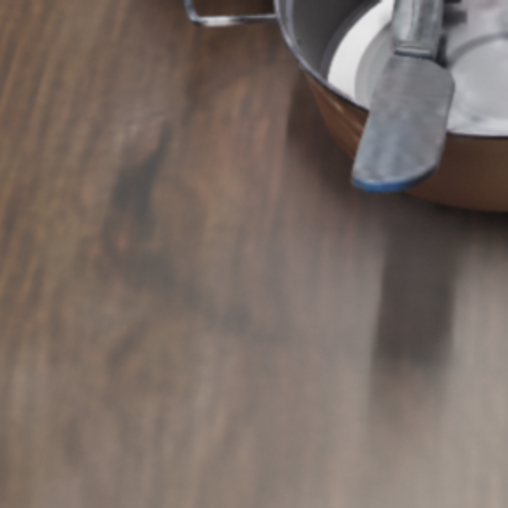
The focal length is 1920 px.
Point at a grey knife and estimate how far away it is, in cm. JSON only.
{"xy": [401, 124], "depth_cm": 36.6}
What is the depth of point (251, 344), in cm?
38.0
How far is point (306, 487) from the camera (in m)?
0.35
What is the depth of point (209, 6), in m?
0.46
